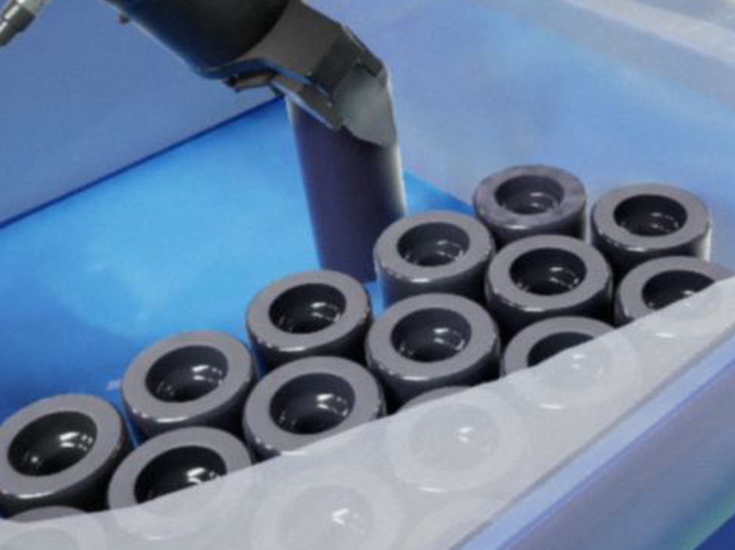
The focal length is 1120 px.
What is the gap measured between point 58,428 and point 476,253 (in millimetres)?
178

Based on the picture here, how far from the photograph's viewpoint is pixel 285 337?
0.441 m

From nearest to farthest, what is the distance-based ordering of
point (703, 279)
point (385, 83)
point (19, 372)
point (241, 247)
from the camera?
point (703, 279) → point (385, 83) → point (19, 372) → point (241, 247)

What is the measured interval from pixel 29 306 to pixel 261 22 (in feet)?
0.910

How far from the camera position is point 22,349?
633mm

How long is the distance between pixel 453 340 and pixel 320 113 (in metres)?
0.117

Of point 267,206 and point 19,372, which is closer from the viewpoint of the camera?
point 19,372

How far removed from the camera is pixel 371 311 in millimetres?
450

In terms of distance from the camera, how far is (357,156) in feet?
1.784

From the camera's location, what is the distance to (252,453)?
0.397 metres

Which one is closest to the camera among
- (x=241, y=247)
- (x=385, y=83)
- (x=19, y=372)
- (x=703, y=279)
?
(x=703, y=279)

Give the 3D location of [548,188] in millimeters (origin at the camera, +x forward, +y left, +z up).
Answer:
(509, -83, 40)

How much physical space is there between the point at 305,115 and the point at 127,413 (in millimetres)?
178

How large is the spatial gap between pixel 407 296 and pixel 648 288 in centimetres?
9.9

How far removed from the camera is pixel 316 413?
0.427m

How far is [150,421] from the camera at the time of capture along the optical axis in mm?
416

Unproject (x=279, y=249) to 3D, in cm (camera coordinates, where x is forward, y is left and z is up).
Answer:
(67.7, 5.2, 1.6)

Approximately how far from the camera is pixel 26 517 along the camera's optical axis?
38.6 cm

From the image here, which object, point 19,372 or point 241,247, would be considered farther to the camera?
point 241,247

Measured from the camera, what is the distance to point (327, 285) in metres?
0.465

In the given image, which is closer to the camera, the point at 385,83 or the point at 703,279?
the point at 703,279

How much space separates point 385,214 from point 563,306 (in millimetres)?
158

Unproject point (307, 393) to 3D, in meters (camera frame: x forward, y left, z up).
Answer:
(0.428, 0.023, -0.045)
